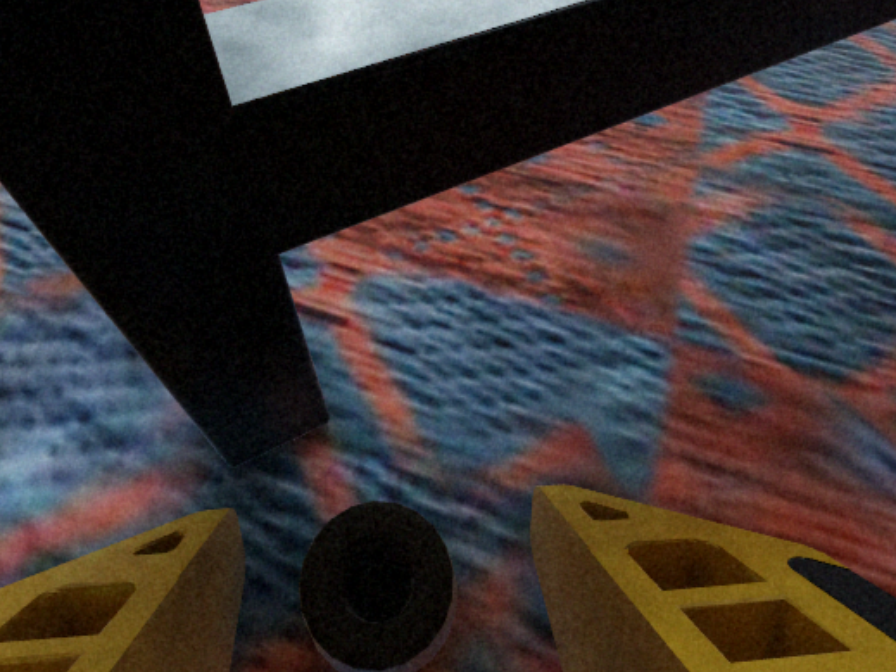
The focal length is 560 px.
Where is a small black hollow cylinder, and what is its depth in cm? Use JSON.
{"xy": [346, 586], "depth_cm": 8.9}
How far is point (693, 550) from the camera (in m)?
0.069
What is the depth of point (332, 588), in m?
0.083
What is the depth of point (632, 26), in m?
0.071
